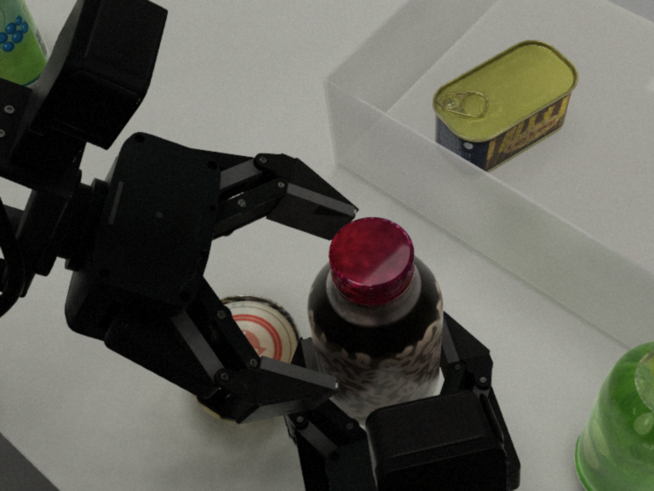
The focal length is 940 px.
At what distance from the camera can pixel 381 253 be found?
16.20 inches

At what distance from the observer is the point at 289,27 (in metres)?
0.780

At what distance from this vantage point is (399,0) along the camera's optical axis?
78.8 cm

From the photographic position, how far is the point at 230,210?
43.7 centimetres

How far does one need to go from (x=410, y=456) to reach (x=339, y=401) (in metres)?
0.176

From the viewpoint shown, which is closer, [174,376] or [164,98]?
[174,376]

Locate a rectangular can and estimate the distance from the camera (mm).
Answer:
(501, 89), 659 mm

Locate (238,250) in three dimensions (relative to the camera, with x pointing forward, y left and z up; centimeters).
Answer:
(66.7, 6.3, -0.3)

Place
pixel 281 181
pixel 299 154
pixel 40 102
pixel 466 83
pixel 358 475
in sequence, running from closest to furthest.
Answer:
pixel 40 102 → pixel 358 475 → pixel 281 181 → pixel 466 83 → pixel 299 154

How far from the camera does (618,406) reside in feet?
1.541

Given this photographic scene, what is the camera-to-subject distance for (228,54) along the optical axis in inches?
30.29

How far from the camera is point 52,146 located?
0.341 m

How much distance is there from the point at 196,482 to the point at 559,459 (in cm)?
22.1

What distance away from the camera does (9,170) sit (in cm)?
35.2

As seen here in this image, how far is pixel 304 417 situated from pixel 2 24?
414 mm

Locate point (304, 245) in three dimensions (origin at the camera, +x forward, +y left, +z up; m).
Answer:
(0.665, 0.016, 0.000)

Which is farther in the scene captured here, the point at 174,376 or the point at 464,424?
the point at 174,376

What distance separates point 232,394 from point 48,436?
25.4 cm
